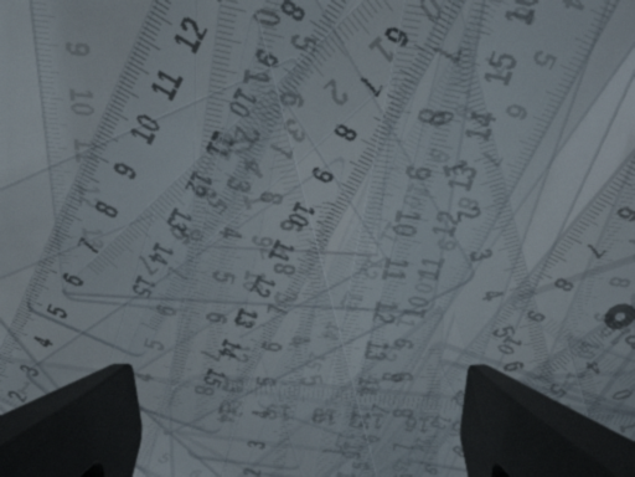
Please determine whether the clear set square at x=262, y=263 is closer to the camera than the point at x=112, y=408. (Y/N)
N
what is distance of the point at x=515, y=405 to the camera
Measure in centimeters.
6.3 cm
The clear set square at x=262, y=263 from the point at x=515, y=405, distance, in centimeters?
5.0 cm
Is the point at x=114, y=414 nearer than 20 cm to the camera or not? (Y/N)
Y
